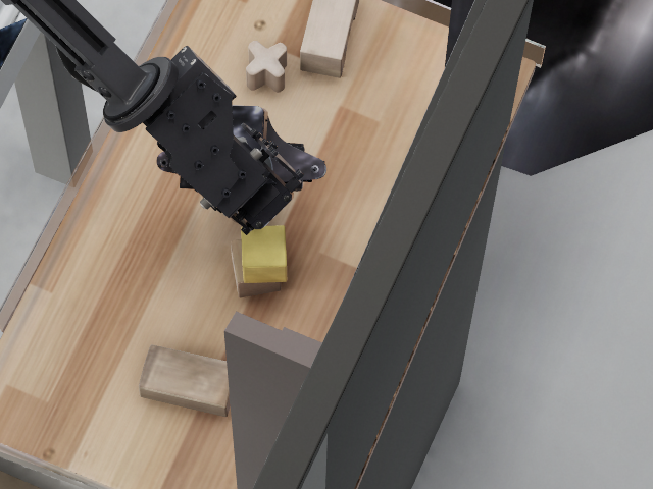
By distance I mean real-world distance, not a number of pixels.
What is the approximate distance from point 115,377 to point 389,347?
0.227m

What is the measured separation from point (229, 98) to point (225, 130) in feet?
0.062

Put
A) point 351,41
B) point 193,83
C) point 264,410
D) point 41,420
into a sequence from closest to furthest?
point 264,410 → point 193,83 → point 41,420 → point 351,41

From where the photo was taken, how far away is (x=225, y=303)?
158.6 cm

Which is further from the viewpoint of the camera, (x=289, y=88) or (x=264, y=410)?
(x=289, y=88)

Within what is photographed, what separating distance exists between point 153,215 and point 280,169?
5.85 inches

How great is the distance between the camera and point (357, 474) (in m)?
1.525

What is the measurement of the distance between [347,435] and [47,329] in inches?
11.15

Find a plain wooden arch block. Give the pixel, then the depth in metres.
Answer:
[344,2], 1.636 metres

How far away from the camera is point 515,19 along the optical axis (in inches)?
47.67

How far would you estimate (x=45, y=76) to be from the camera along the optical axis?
78.73 inches

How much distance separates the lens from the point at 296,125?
1.633m

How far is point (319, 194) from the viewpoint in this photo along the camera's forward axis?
161.5 cm

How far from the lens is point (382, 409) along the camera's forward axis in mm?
1520

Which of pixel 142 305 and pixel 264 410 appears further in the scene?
pixel 142 305

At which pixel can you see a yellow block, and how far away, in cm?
(271,248), 153.9 cm

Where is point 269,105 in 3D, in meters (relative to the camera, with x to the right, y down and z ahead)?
(-0.038, -0.093, 1.638)

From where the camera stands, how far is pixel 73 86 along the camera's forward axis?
2.067 m

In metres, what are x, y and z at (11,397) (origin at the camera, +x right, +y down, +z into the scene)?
(-0.200, 0.097, 1.560)
